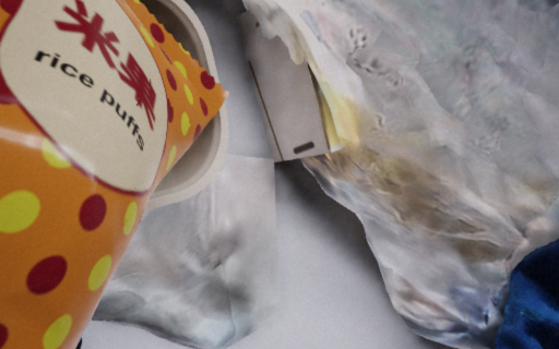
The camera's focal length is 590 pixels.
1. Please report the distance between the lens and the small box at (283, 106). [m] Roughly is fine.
0.36 metres.
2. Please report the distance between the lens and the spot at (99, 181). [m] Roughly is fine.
0.15 metres.
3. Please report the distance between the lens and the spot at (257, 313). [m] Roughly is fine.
0.36 metres.
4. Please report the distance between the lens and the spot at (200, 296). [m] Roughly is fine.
0.33 metres.
